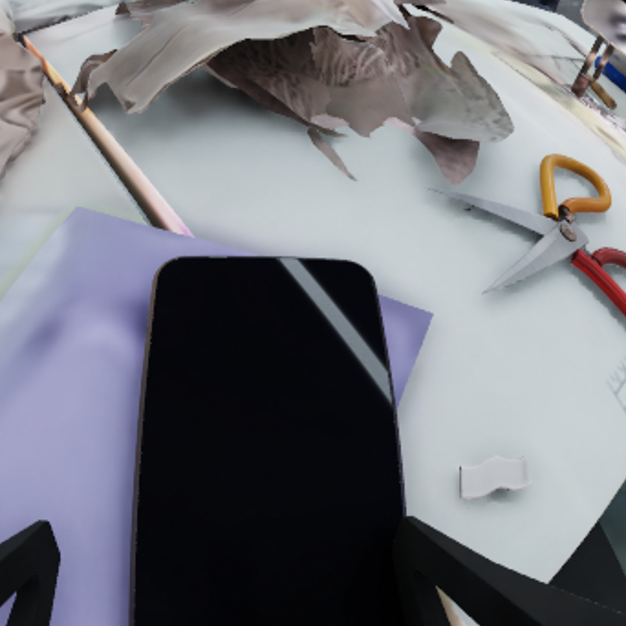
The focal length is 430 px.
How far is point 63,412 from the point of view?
118 millimetres

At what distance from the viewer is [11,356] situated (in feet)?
0.41

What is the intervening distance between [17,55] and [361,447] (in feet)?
1.12

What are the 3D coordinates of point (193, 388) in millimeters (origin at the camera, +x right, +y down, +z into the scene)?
(-35, 22, 119)

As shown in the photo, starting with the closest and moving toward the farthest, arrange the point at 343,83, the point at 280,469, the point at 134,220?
the point at 280,469 < the point at 134,220 < the point at 343,83

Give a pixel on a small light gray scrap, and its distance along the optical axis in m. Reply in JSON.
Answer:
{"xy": [504, 478], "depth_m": 0.129}

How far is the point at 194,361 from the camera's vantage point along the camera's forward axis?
4.88 inches

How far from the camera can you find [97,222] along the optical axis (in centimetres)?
16.2

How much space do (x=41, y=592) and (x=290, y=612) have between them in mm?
64

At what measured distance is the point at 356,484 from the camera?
113 mm

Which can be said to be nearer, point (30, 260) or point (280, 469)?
point (280, 469)

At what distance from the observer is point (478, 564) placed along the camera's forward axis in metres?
0.07

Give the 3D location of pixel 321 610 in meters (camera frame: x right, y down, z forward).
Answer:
(0.005, 0.076, 0.093)

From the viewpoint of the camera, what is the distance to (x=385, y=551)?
0.10m

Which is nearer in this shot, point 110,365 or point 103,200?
point 110,365

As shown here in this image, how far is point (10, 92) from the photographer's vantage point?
0.676 ft

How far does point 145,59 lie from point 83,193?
83mm

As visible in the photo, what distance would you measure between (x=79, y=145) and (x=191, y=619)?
22.4 centimetres
